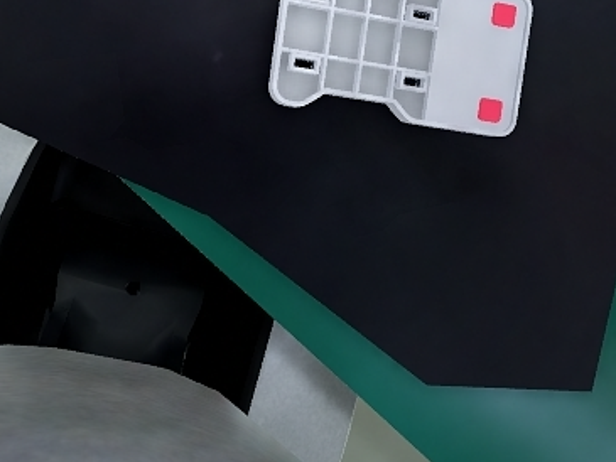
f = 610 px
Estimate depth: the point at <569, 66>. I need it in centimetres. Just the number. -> 31.2
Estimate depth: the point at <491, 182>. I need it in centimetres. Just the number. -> 31.3
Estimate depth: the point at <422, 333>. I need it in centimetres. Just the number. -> 31.7
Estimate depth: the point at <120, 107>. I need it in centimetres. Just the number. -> 26.1
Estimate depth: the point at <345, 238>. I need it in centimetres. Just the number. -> 29.8
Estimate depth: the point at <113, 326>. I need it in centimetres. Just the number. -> 73.3
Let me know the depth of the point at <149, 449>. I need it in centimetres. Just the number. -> 16.2
